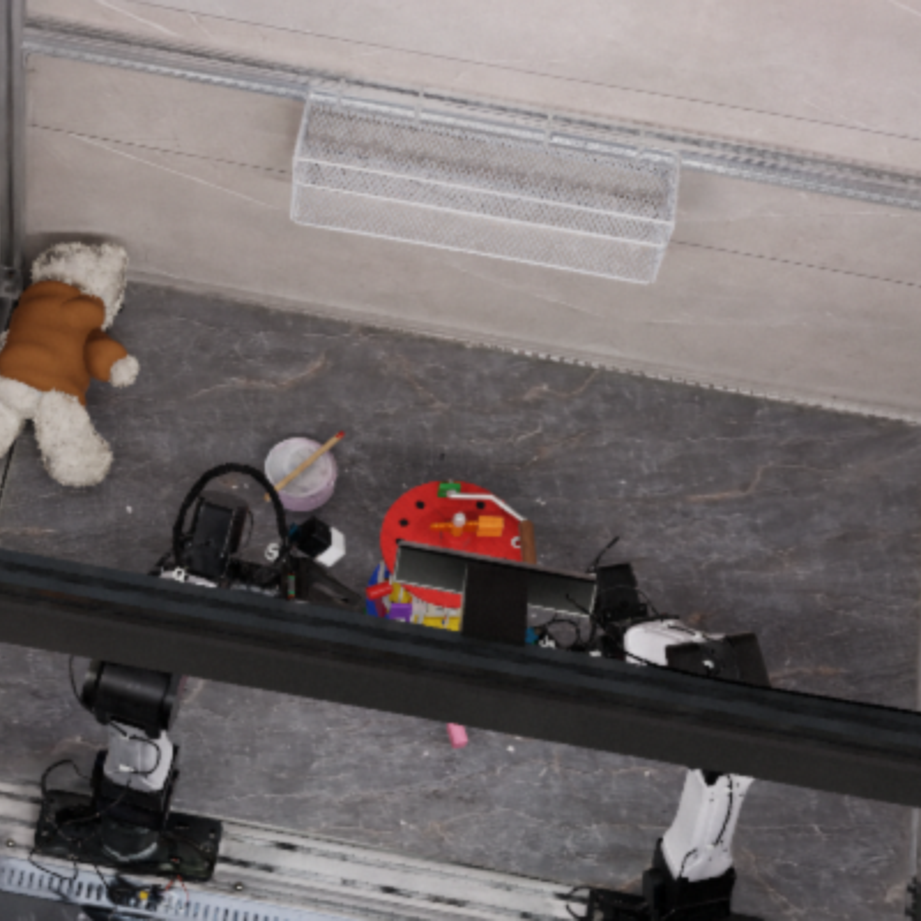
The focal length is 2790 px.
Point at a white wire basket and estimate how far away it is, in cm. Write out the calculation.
Location: (302, 141)
Endpoints: (294, 156), (676, 219)
Apparent size = sqrt((676 - 294)^2 + (219 - 156)^2) = 387 px
True size ≈ 45.1 cm
Depth = focal length * true size / apparent size = 2790 * 45.1 / 387 = 325.1 cm
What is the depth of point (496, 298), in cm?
348.5
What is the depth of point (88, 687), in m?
2.73
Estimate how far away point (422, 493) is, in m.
3.16
